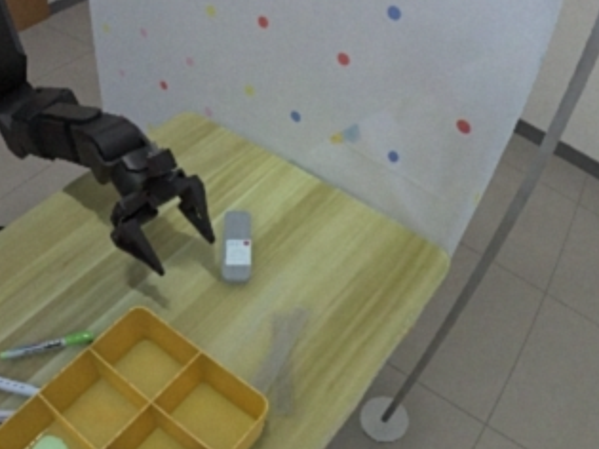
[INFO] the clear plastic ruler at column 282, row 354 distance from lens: 28 inches
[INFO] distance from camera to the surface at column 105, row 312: 28 inches
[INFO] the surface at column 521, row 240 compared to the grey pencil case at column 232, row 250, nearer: the grey pencil case at column 232, row 250
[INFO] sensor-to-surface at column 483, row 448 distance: 55 inches
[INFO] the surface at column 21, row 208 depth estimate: 70 inches
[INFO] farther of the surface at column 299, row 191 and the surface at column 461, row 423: the surface at column 461, row 423
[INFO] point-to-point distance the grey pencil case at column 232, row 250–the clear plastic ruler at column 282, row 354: 7 inches
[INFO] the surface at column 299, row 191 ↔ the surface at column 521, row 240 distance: 53 inches
